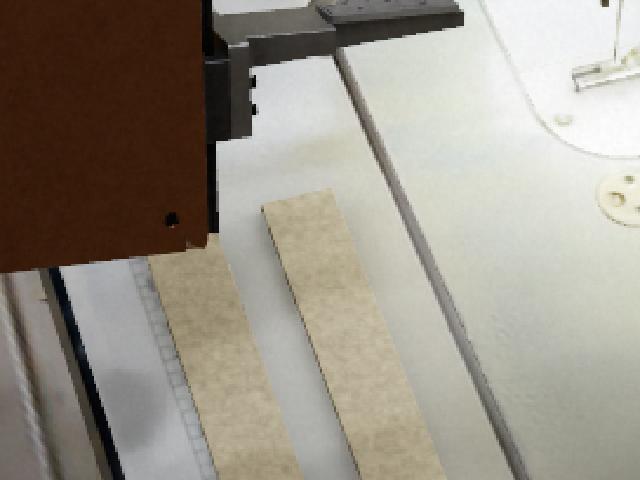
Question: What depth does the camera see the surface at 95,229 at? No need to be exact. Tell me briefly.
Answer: 0.69 metres or so.

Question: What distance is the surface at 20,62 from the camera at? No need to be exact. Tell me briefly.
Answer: I'd estimate 0.67 metres.

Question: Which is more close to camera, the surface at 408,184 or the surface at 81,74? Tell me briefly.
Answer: The surface at 81,74 is closest.

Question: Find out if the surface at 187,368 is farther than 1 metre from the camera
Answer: No.

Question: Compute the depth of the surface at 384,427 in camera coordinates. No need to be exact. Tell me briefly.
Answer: Somewhere near 0.75 metres.

